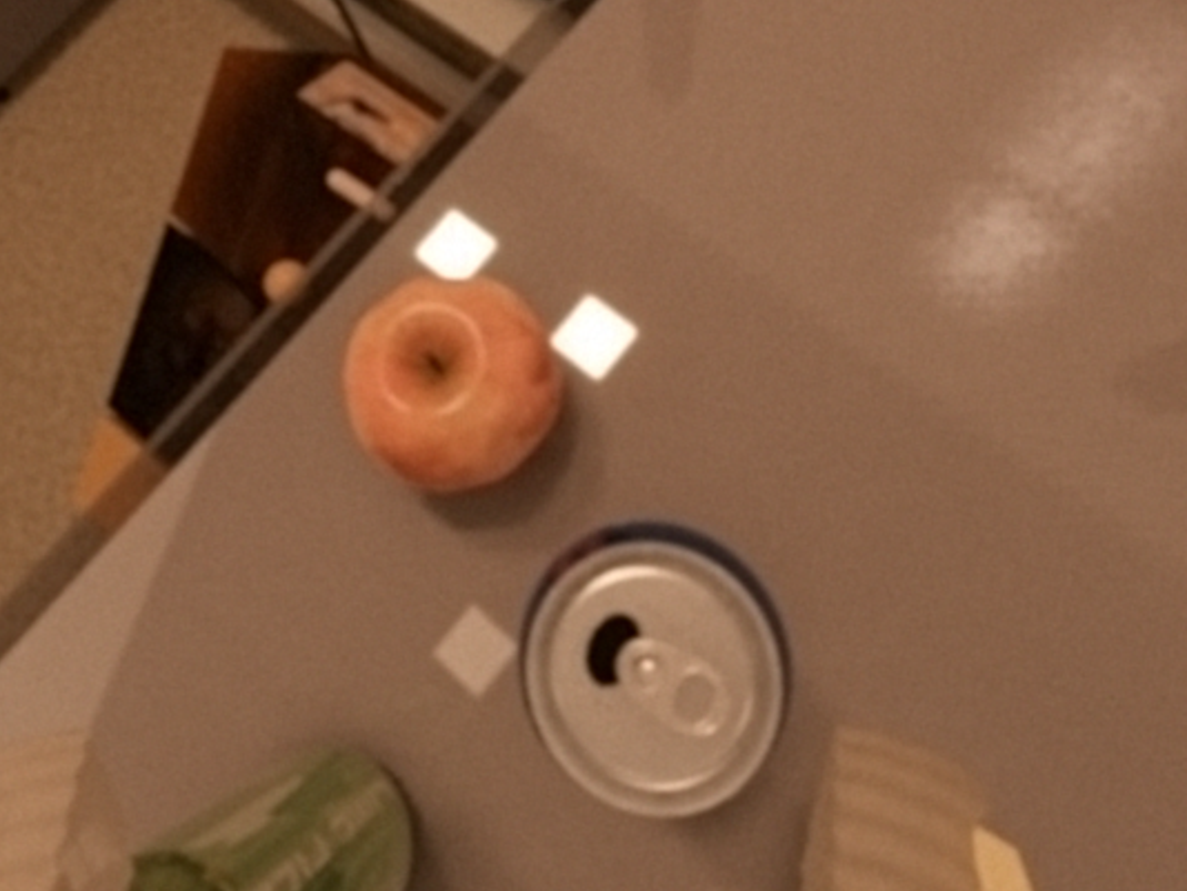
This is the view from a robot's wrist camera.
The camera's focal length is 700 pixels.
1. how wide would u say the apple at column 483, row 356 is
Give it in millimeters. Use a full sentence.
A gripper closing on the apple at column 483, row 356 needs an opening of about 75 mm.
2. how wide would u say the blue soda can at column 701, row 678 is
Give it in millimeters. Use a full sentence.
A gripper closing on the blue soda can at column 701, row 678 needs an opening of about 63 mm.
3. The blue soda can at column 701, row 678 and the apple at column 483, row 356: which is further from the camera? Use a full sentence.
Measured from the camera, the farther of the blue soda can at column 701, row 678 and the apple at column 483, row 356 is the apple.
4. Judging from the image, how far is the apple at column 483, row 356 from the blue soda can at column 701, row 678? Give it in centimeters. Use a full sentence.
In the real scene, the apple at column 483, row 356 and the blue soda can at column 701, row 678 are separated by 11.8 cm, point to point.
